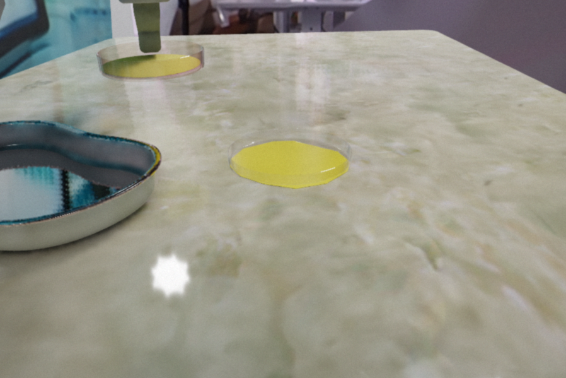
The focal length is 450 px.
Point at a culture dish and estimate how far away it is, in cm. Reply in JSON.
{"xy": [304, 147], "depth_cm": 33.8}
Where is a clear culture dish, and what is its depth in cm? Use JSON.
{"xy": [119, 67], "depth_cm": 32.2}
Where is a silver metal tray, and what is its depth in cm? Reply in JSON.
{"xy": [21, 179], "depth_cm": 30.6}
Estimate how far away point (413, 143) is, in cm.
34.5
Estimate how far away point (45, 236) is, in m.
0.223
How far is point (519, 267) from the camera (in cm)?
20.2
